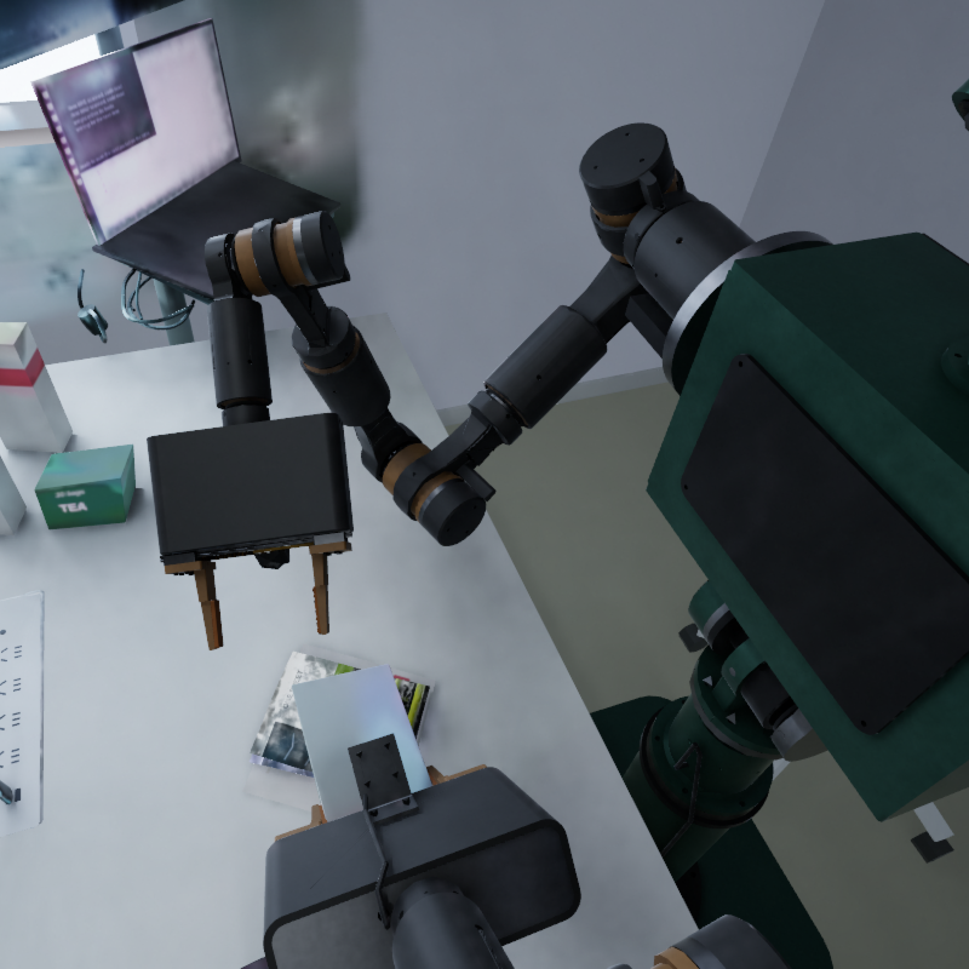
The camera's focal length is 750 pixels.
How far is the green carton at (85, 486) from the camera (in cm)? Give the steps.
Real span ≈ 12.5 cm
Endpoints: (35, 492), (135, 482)
Span in pixels = √((135 − 35)² + (492 − 482)²) = 100 px
Distance from the camera = focal length × real span ÷ span in pixels = 750 × 12.5 ÷ 100 = 93.8 cm
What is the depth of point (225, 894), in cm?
69.2
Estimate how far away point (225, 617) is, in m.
0.890
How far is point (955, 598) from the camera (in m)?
0.412
